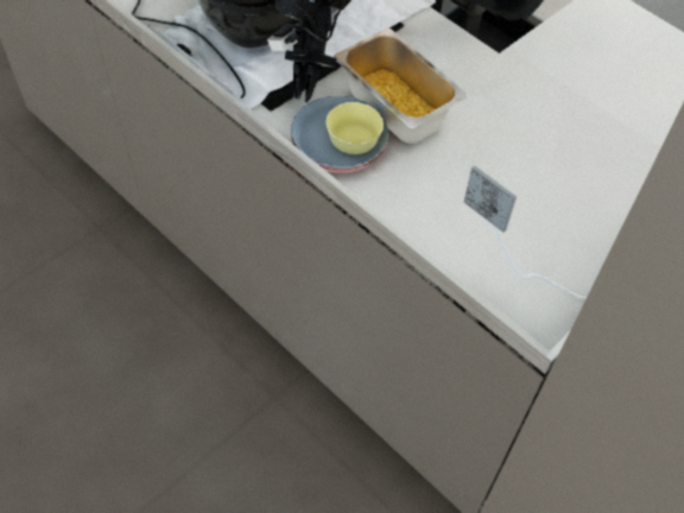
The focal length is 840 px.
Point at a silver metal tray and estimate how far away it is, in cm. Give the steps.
Pixel: (430, 84)
Endpoints: (351, 45), (442, 124)
Size in the image = √((442 − 351)² + (124 − 45)²) = 121 px
Physical size ≈ 26.0 cm
Distance from the camera = focal length × physical size ÷ size in the image = 840 × 26.0 ÷ 121 = 180.5 cm
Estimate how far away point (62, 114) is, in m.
2.602
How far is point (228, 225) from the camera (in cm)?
215.1
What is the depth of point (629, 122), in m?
1.875
